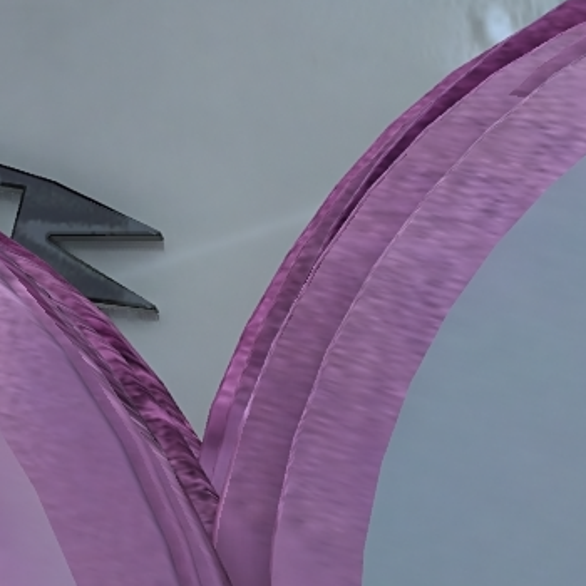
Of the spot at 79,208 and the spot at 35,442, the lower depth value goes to the spot at 35,442.
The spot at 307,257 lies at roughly 21.5 cm from the camera.
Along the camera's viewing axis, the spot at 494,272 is 19.5 cm out.
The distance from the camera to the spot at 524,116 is 19.9 cm.
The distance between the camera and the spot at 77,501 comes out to 18.0 cm.
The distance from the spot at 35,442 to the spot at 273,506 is 3.0 cm.
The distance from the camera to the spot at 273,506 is 19.7 cm.
